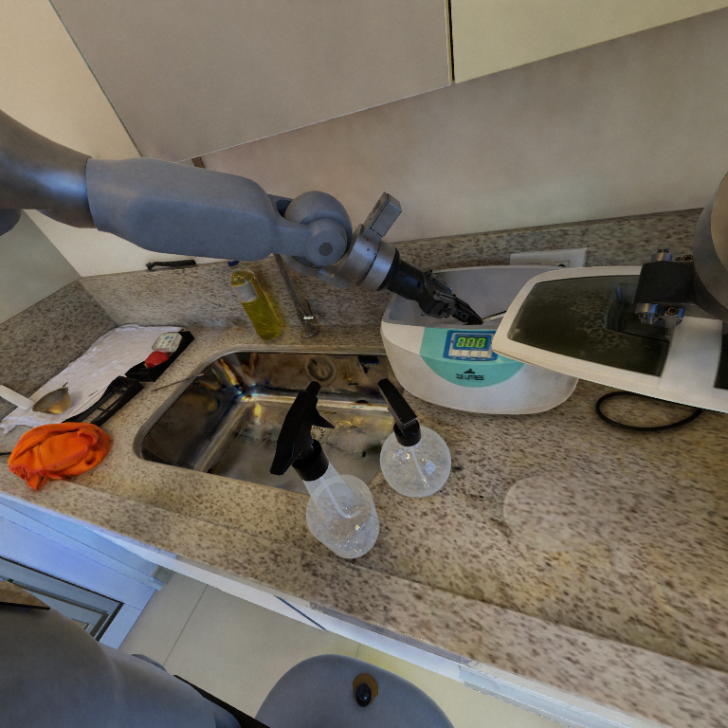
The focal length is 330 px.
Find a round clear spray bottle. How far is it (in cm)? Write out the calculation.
Location: (410, 471)
Opposite edges: (381, 470), (450, 455)
Apparent size = sqrt((450 - 381)**2 + (470 - 455)**2) = 71 px
Real size ~ 9.3 cm
Depth = focal length * real size / apparent size = 330 * 9.3 / 71 = 43.2 cm
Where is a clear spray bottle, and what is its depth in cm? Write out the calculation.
Location: (331, 500)
Opposite edges: (310, 532), (370, 492)
Apparent size = sqrt((370 - 310)**2 + (532 - 492)**2) = 72 px
Real size ~ 8.3 cm
Depth = focal length * real size / apparent size = 330 * 8.3 / 72 = 38.0 cm
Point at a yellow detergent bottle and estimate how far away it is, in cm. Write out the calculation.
Location: (267, 318)
Opposite edges: (237, 270), (274, 339)
Apparent size = sqrt((274 - 237)**2 + (339 - 270)**2) = 78 px
Real size ~ 18.9 cm
Depth = focal length * real size / apparent size = 330 * 18.9 / 78 = 80.0 cm
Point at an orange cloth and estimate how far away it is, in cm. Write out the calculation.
Location: (57, 452)
Opposite edges: (48, 423), (68, 479)
Apparent size = sqrt((68 - 48)**2 + (479 - 423)**2) = 59 px
Real size ~ 12.3 cm
Depth = focal length * real size / apparent size = 330 * 12.3 / 59 = 68.8 cm
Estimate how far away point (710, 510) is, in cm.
37.3
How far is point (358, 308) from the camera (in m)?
0.784
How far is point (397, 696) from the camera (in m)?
0.789
